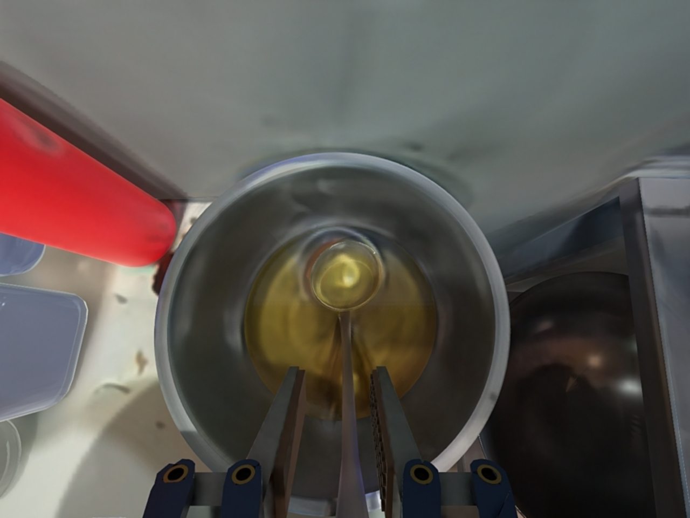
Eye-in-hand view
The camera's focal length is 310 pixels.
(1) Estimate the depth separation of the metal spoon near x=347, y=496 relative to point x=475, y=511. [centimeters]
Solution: 5.8 cm.
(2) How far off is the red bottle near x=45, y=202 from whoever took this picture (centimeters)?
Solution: 15.8 cm.
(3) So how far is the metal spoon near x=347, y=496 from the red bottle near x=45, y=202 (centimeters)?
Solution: 20.3 cm.
